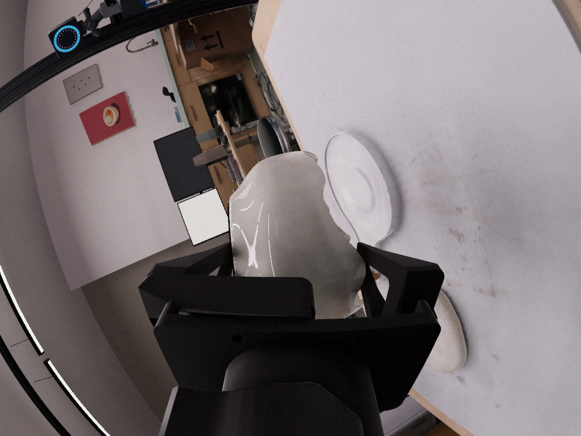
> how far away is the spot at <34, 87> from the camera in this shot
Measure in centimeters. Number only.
82.2
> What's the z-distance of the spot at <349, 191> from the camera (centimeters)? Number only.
42.9
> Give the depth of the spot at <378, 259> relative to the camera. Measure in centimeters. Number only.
14.4
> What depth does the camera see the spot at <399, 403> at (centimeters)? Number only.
10.8
